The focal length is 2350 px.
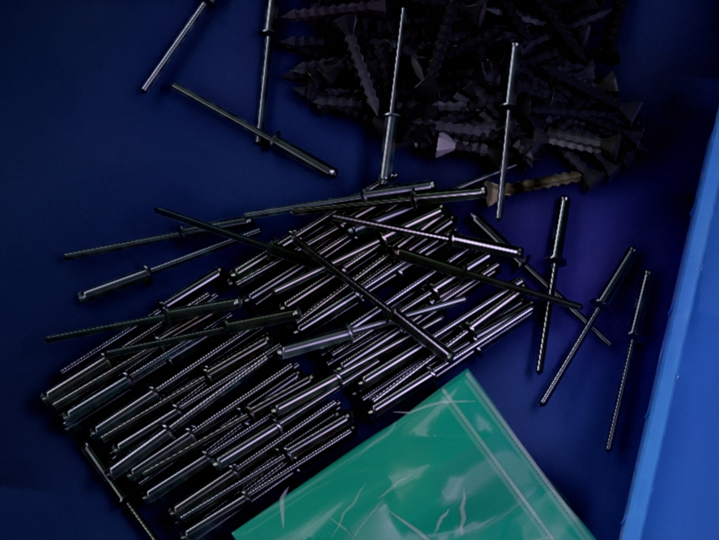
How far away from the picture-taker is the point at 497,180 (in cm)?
59.5

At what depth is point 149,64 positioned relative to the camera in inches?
23.87

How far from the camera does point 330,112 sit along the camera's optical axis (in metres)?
0.601

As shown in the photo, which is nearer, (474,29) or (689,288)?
(689,288)

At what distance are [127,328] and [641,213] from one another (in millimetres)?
132

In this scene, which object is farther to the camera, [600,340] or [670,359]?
[600,340]

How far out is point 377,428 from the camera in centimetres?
57.4

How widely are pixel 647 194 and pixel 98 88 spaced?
0.143m

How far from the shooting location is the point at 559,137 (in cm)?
59.1

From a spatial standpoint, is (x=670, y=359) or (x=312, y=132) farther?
(x=312, y=132)

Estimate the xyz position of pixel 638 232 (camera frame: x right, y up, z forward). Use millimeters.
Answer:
(70, 9, 590)

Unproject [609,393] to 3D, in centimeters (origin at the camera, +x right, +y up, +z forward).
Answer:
(6.1, -3.0, 57.7)

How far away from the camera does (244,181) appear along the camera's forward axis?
596 mm

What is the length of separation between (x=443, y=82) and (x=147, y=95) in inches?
3.01

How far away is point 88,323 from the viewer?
0.584 meters

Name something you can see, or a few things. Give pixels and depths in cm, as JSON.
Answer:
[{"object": "rivet", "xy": [114, 468], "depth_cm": 56.0}, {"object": "loose silver pin", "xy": [148, 82], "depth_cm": 60.0}]

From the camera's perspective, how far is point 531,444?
57.3cm

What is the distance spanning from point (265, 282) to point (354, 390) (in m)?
0.034
